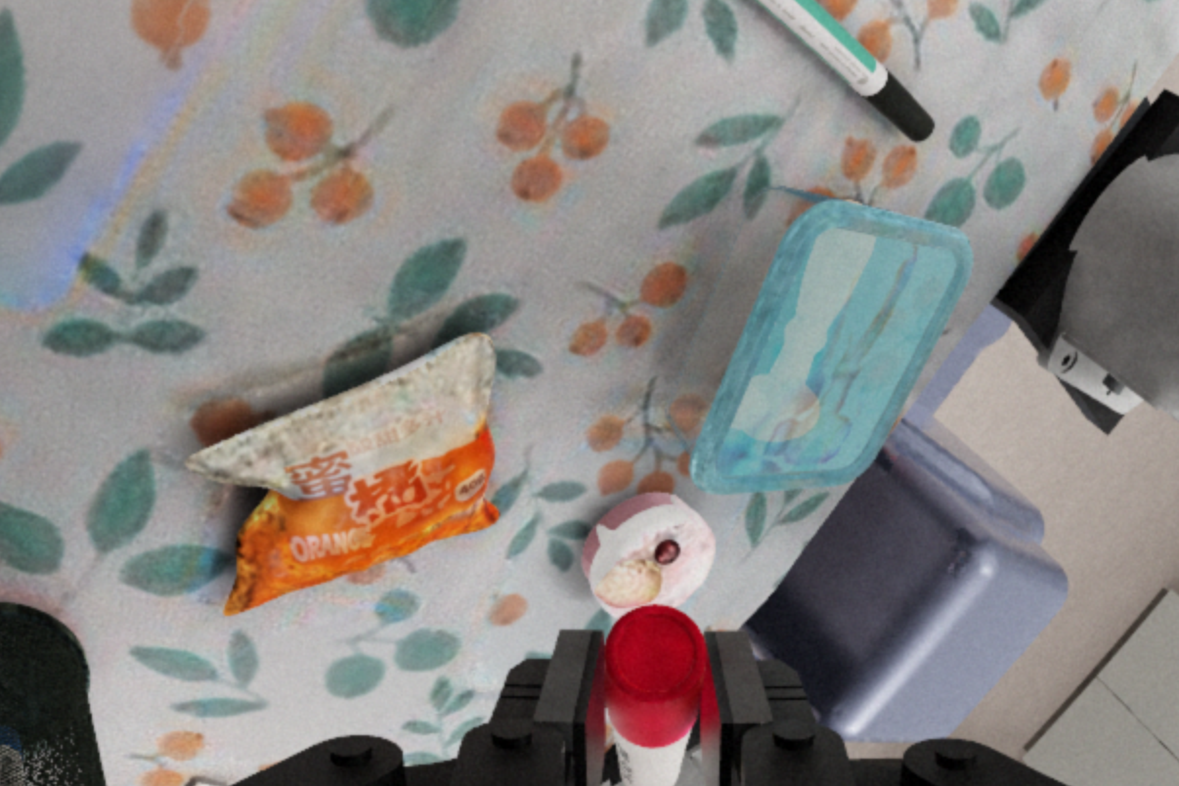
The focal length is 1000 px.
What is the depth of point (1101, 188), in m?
0.522
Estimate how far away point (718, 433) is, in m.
0.417
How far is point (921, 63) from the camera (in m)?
0.408
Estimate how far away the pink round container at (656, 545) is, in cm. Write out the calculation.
True size ~ 6.3 cm
Edges: (600, 602), (691, 510)
Size in the image = sqrt((691 - 600)**2 + (602 - 510)**2) = 129 px
Distance from the camera = focal length * true size / size in the image = 1000 * 6.3 / 129 = 48.8 cm
